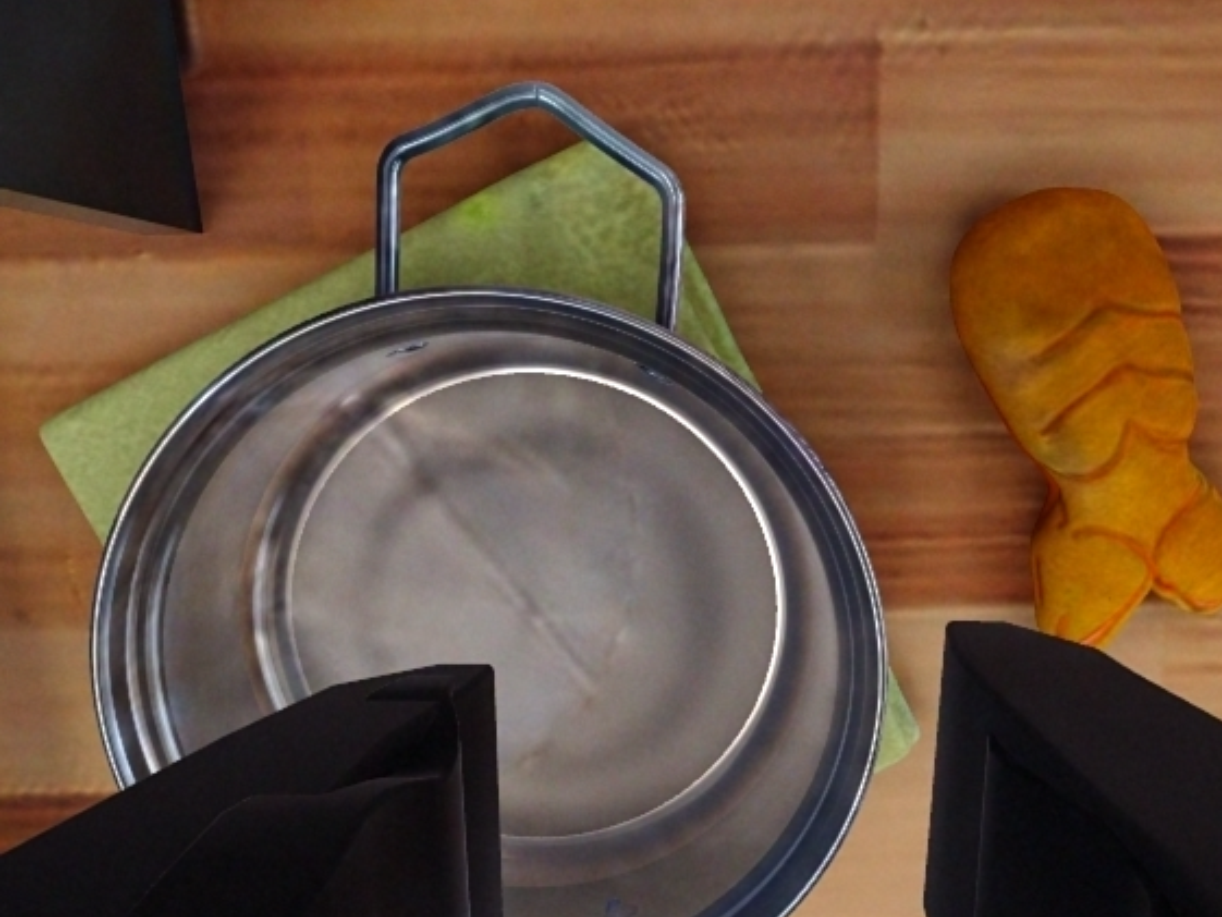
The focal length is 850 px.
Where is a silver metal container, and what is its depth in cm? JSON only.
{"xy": [674, 854], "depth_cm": 13.9}
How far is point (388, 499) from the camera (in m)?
0.135
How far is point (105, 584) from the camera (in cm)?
10.5
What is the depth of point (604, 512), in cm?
13.5
